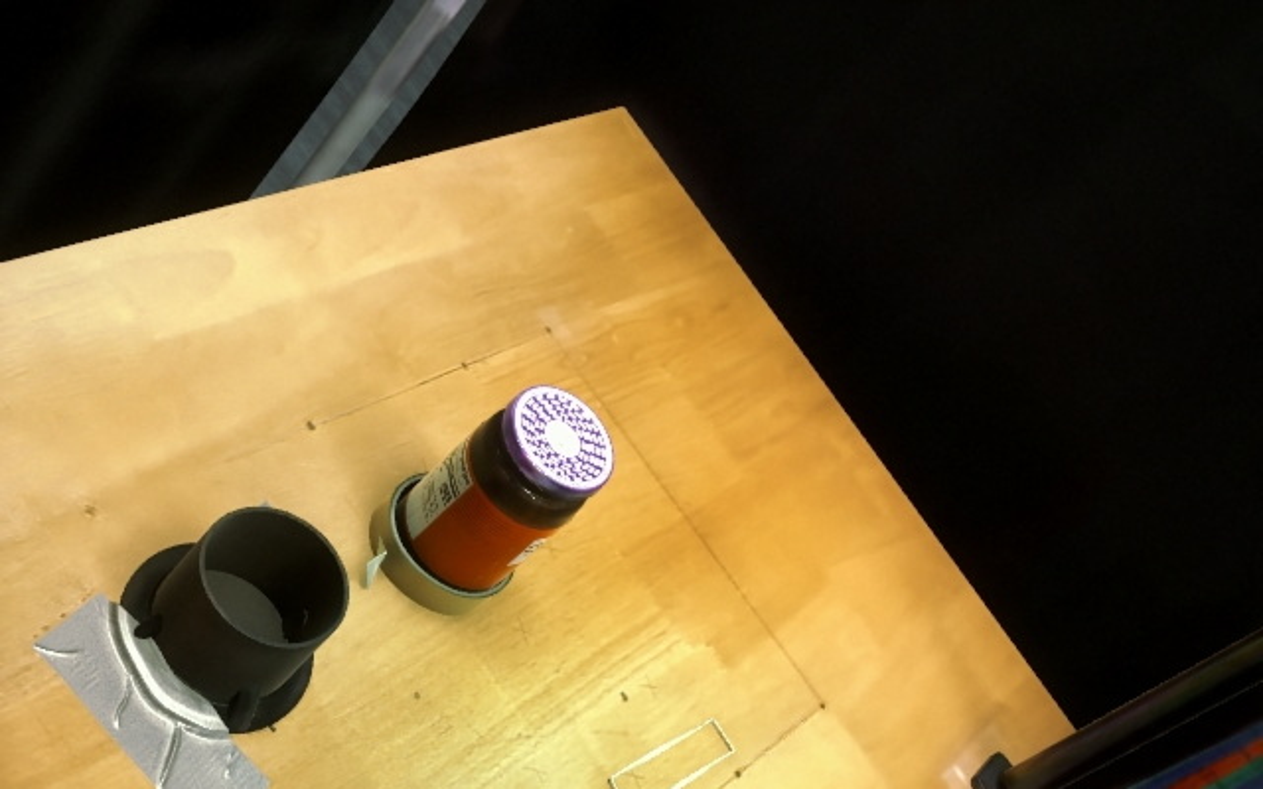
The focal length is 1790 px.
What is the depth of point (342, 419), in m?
1.041
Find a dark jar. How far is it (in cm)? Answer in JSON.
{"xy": [492, 511], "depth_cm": 94.4}
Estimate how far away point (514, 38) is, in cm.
142.7
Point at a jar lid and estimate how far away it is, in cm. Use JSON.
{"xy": [561, 456], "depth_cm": 93.9}
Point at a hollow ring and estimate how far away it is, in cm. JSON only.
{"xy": [409, 573], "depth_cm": 98.4}
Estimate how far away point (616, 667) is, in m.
1.065
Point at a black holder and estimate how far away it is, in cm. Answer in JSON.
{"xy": [223, 626], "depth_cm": 84.0}
